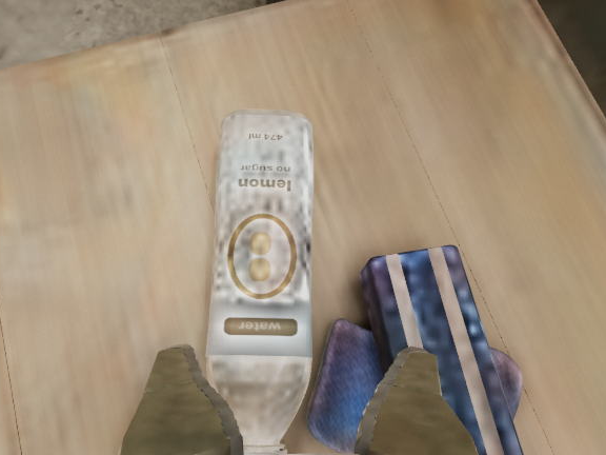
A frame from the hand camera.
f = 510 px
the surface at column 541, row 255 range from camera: 35.1 cm.
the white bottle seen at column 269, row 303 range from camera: 27.1 cm.
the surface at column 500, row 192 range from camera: 36.4 cm.
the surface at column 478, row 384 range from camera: 27.0 cm.
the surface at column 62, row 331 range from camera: 31.4 cm.
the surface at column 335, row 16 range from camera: 40.4 cm.
